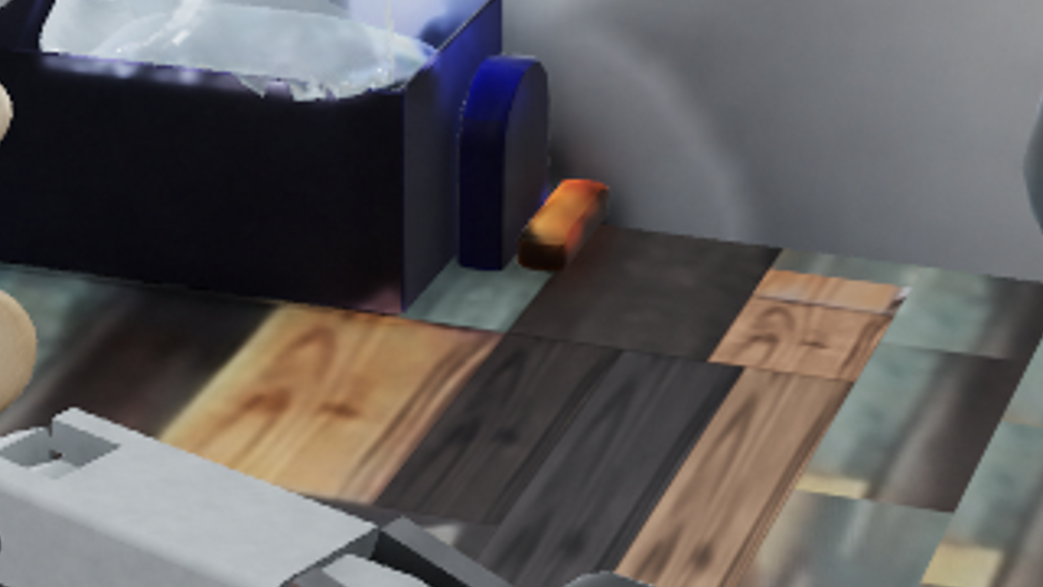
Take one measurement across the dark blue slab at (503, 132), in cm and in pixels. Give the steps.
True span ≈ 8.1 cm
Endpoints: (503, 55), (503, 269)
Apparent span = 269 - 55 = 214 px
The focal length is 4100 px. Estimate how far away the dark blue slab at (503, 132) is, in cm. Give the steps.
Depth = focal length · true span / apparent span = 4100 · 8.1 / 214 = 155.2 cm
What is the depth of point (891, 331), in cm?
147.4
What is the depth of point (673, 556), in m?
1.32
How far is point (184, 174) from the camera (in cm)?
151.4
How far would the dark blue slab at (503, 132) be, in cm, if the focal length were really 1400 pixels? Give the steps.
Depth = focal length · true span / apparent span = 1400 · 8.1 / 214 = 53.0 cm
